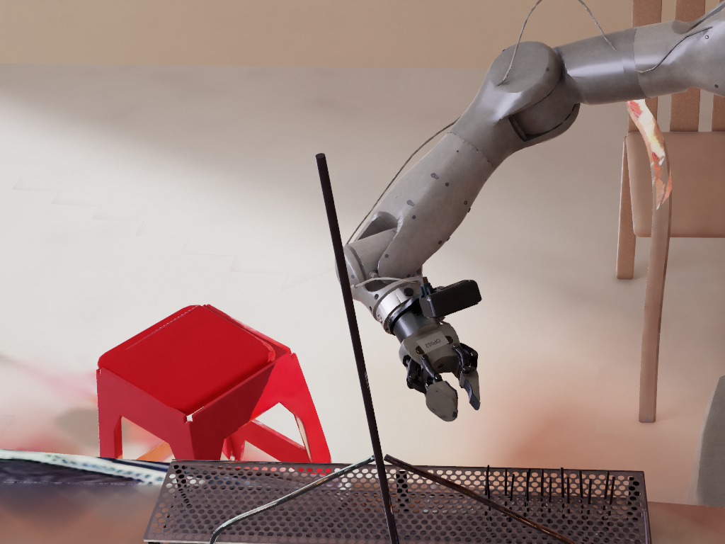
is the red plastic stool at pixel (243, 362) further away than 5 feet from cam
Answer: Yes.
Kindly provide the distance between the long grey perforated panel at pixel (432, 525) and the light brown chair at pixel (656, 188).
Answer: 3.4 feet.
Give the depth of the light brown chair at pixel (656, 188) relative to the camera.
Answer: 7.4 feet.
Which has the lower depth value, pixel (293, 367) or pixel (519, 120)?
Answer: Pixel (519, 120).
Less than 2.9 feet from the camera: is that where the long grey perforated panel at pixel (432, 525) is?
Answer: No.
